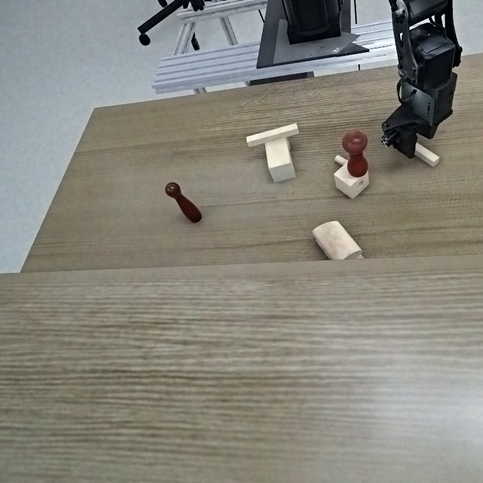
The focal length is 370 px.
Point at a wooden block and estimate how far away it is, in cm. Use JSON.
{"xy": [331, 237], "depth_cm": 40.7}
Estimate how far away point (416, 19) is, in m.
0.320
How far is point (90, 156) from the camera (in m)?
0.612
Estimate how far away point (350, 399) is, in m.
0.231
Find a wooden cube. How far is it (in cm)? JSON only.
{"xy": [355, 183], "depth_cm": 44.3}
